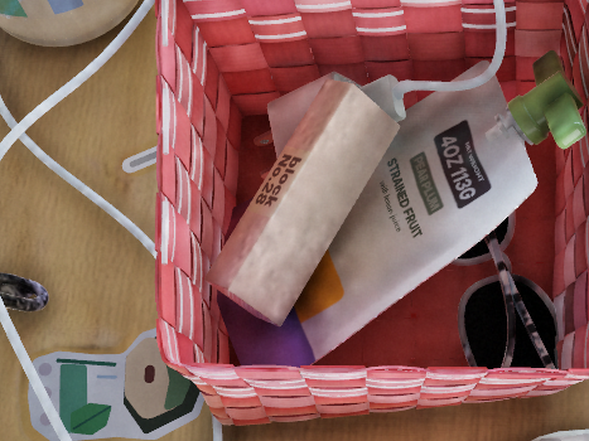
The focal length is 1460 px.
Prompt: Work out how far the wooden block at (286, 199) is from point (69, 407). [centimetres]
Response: The segment joining the wooden block at (286, 199) and point (69, 407) has a length of 10.9 centimeters.

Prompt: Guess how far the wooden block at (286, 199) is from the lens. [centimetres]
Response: The depth of the wooden block at (286, 199) is 44.6 centimeters.

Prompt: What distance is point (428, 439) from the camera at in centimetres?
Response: From the viewpoint of this photo, point (428, 439) is 47.5 centimeters away.

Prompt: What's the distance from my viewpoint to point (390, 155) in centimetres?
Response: The z-distance from the camera to point (390, 155) is 48.0 centimeters.

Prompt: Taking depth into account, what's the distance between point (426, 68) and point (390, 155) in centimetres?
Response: Point (426, 68) and point (390, 155) are 3.5 centimeters apart.

